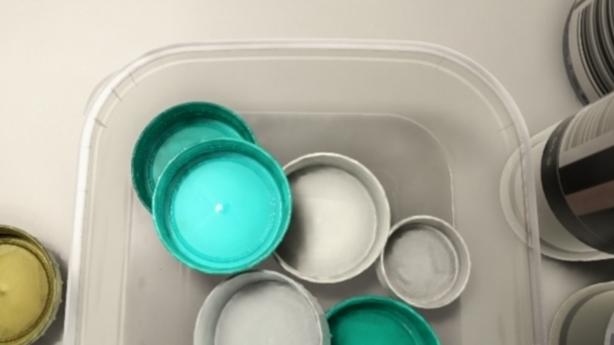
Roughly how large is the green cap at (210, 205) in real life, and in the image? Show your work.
Physical size ≈ 4.1 cm
Edge pixels: (152, 205), (292, 205)
Apparent size = 292 − 152 = 140 px
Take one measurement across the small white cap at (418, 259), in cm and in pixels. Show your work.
Physical size ≈ 2.7 cm
Edge pixels: (384, 244), (467, 282)
Apparent size = √((467 − 384)² + (282 − 244)²) = 91 px
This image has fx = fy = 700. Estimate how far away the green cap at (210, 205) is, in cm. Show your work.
Distance = focal length × physical size ÷ apparent size = 700 × 4.1 ÷ 140 = 20.5 cm
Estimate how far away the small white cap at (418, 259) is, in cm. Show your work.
Distance = focal length × physical size ÷ apparent size = 700 × 2.7 ÷ 91 = 20.8 cm
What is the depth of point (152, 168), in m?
0.232
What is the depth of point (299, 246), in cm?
22.5
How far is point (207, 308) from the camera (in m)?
0.213
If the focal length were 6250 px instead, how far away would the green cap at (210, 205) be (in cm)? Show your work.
Distance = focal length × physical size ÷ apparent size = 6250 × 4.1 ÷ 140 = 183.0 cm
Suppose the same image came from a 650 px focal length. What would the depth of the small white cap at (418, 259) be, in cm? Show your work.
Distance = focal length × physical size ÷ apparent size = 650 × 2.7 ÷ 91 = 19.3 cm
